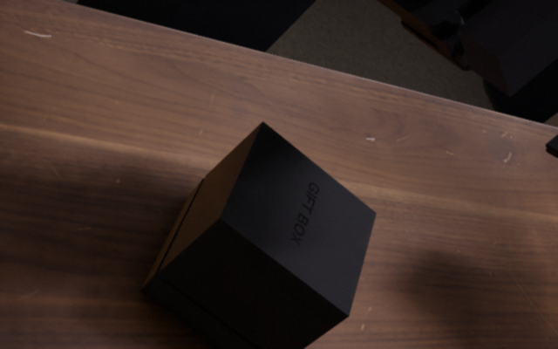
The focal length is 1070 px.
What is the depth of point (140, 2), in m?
1.16
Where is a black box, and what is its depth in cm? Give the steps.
Position in the image: (289, 244)
Endpoints: (222, 321), (329, 174)
Size in the image = √((329 − 222)² + (321 − 174)²) = 182 px
Real size ≈ 10.4 cm
Depth = focal length × real size / size in the image = 1070 × 10.4 / 182 = 61.1 cm
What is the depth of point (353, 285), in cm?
57.9
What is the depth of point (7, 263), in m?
0.55
